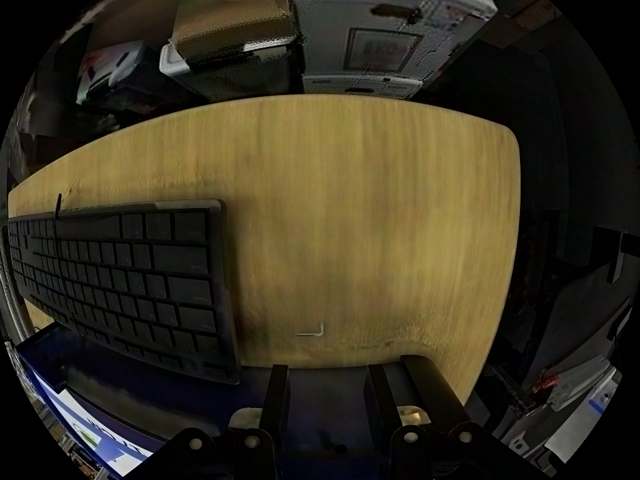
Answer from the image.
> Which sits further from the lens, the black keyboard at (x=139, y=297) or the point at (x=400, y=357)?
the point at (x=400, y=357)
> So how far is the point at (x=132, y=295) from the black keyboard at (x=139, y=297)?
0.3 in
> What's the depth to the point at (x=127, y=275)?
4.5 in
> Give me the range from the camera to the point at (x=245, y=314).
6.0 in
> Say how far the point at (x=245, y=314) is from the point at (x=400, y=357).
5.0 in
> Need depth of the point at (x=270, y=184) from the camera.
5.4 in
